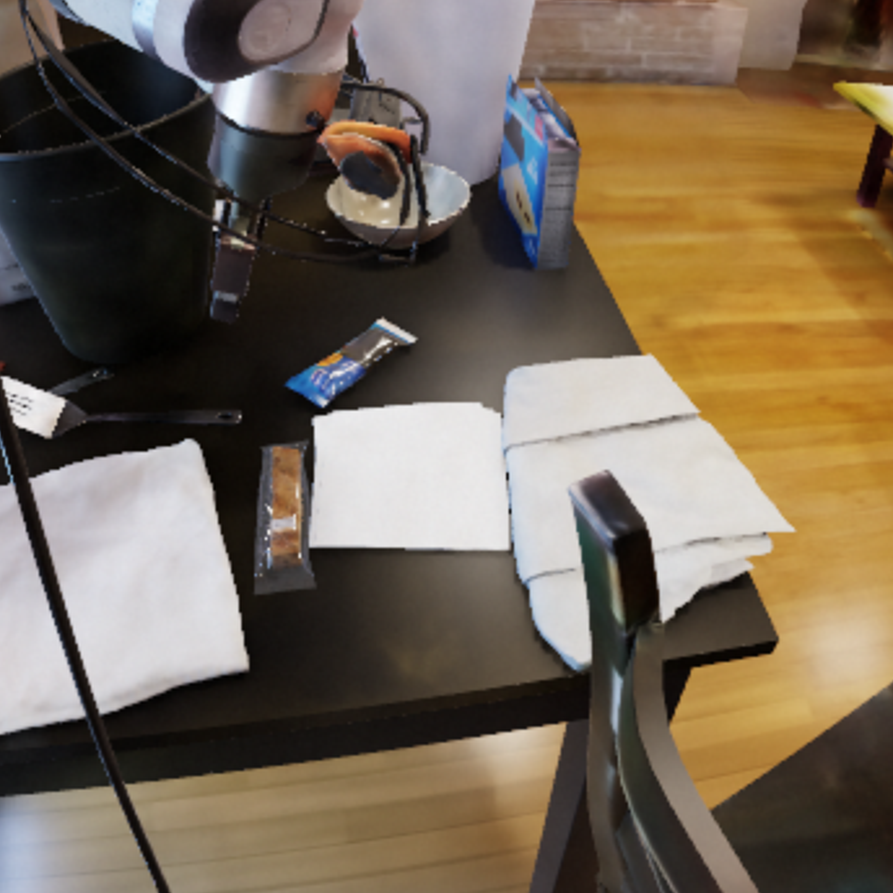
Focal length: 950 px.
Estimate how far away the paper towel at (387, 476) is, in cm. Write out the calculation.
Actual span ≈ 16.7 cm
Edge pixels: (314, 476), (506, 476)
Span in pixels = 506 − 314 = 192 px
Distance = focal length × actual span ÷ span in pixels = 950 × 16.7 ÷ 192 = 82.6 cm
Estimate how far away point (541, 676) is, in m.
0.699
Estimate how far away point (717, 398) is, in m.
2.098
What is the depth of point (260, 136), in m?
0.591
